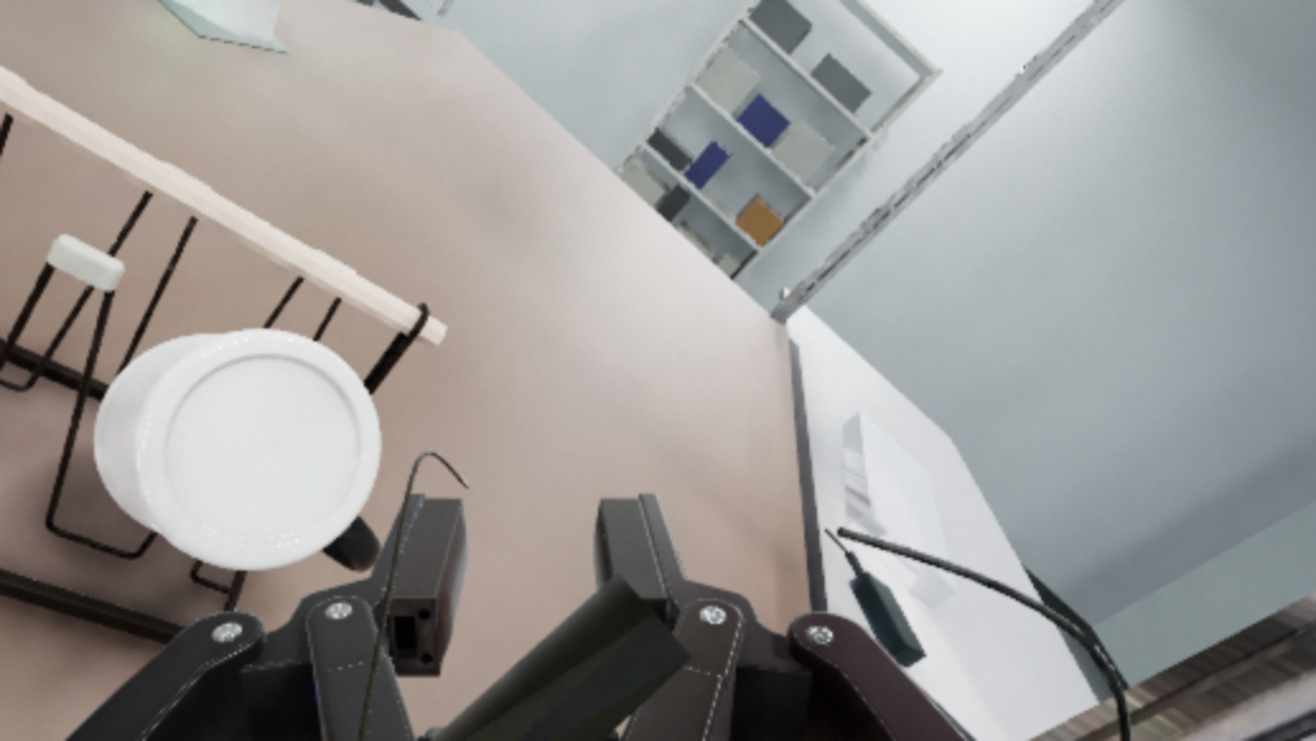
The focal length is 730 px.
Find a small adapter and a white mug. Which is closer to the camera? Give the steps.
Small adapter: pixel (876, 594), depth: about 91.9 cm
White mug: pixel (250, 485), depth: about 26.1 cm
Compare the depths: 26.1 < 91.9
Closer to the camera: white mug
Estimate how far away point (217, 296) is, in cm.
53.2
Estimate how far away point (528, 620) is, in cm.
50.4
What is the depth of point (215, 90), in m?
0.758
